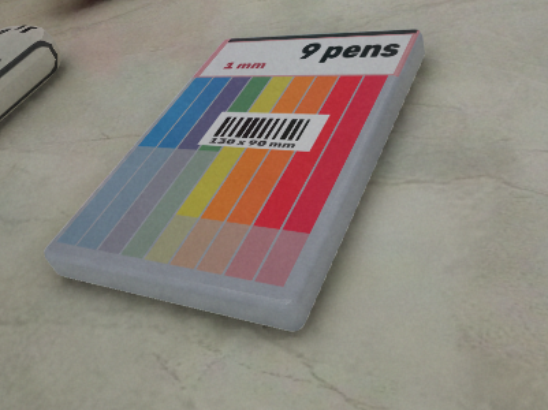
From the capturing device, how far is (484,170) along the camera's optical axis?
0.618ft

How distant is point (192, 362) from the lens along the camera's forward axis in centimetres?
16.9

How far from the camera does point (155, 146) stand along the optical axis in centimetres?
22.9

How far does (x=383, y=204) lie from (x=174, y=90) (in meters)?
0.140

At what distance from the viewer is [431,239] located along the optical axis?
175 mm

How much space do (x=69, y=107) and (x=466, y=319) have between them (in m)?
0.235

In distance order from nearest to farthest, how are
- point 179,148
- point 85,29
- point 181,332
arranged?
point 181,332 < point 179,148 < point 85,29

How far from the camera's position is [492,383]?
0.140 meters

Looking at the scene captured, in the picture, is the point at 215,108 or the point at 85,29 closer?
the point at 215,108

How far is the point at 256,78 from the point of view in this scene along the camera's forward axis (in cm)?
24.4

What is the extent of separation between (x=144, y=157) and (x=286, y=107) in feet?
0.190

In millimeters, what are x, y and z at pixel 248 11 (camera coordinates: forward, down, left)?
(330, -111, 15)

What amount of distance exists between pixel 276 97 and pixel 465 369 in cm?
12.5

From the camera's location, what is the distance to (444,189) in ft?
0.615

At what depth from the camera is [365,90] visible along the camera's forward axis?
21.5 centimetres

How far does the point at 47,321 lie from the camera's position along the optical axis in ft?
0.646

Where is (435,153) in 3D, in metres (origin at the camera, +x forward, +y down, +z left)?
(0.200, -0.018, -0.054)

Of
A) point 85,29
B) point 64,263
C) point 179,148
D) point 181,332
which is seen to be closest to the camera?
point 181,332

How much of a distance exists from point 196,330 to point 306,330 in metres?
0.034

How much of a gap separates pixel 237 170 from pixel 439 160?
2.67 inches

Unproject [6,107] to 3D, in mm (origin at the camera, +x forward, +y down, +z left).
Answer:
(315, -53, 146)

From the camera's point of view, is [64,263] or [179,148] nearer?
[64,263]
